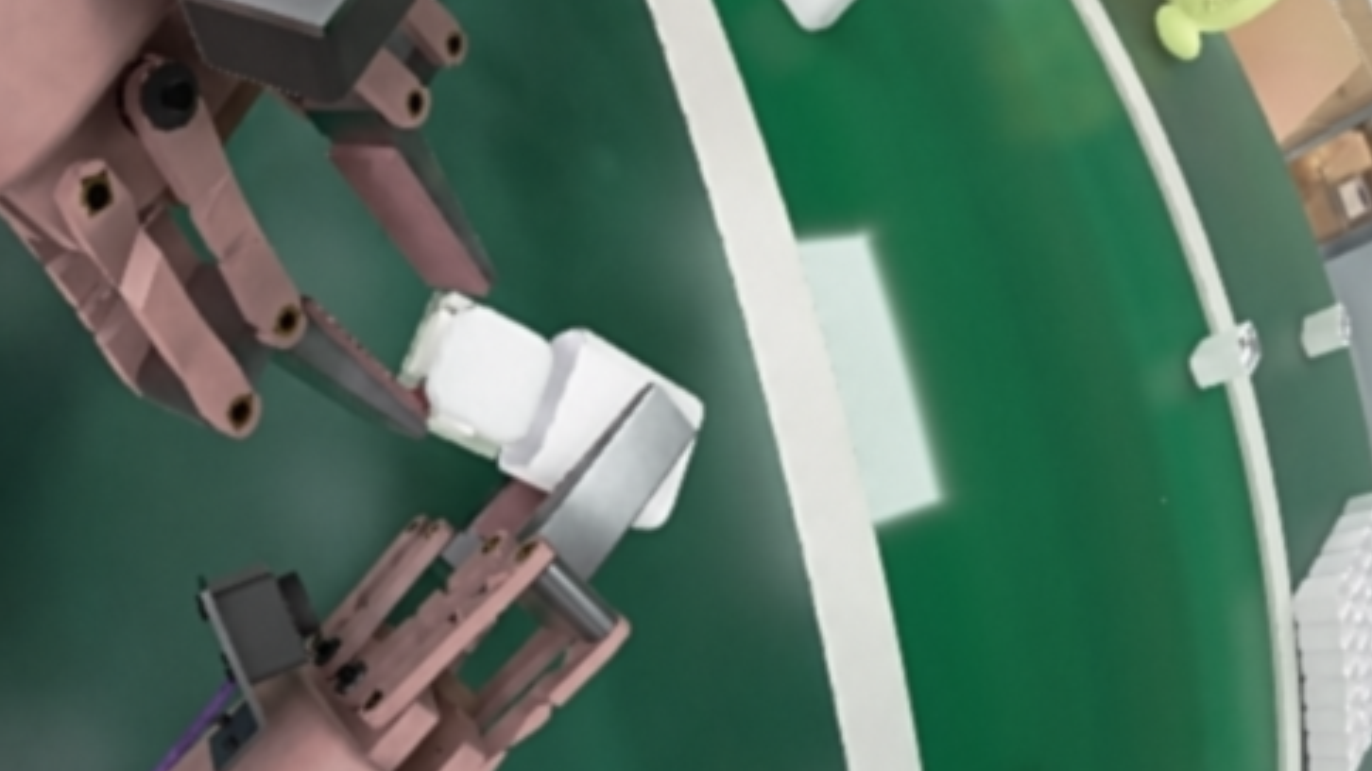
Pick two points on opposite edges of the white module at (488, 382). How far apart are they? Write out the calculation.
True size ≈ 3.8 cm
Edge pixels: (411, 347), (538, 405)
Apparent size = √((538 − 411)² + (405 − 347)²) = 140 px
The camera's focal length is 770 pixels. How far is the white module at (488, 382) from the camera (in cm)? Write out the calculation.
Distance from the camera = focal length × true size / apparent size = 770 × 3.8 / 140 = 20.9 cm
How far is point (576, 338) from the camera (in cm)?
22.3
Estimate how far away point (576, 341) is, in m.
0.23
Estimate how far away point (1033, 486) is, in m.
0.37
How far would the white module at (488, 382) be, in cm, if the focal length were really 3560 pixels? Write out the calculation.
Distance from the camera = focal length × true size / apparent size = 3560 × 3.8 / 140 = 96.6 cm
